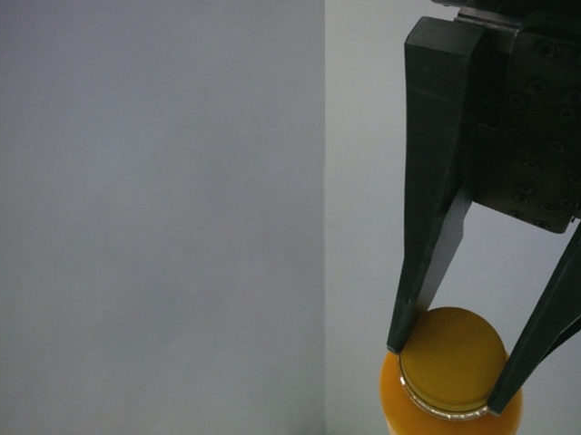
i need the depth for point x=211, y=252
I'd estimate 66.0 centimeters.
i need the depth for point x=497, y=149
I'd estimate 18.0 centimeters.
i need the depth for point x=112, y=234
I'd estimate 56.5 centimeters.
